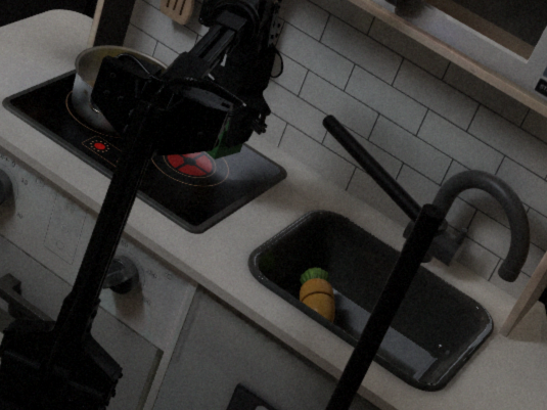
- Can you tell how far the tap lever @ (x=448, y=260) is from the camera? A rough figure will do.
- 1.3 m
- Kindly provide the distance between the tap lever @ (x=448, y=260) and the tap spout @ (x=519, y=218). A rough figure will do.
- 0.1 m
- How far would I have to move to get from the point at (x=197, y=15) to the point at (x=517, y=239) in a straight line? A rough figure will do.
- 0.5 m
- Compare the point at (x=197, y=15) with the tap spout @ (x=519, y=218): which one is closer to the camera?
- the tap spout @ (x=519, y=218)
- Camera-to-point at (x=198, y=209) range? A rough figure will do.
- 1.3 m
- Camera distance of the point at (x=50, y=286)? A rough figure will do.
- 1.3 m
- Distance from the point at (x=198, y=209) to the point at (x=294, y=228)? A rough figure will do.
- 0.1 m
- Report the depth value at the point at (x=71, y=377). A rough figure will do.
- 1.0 m
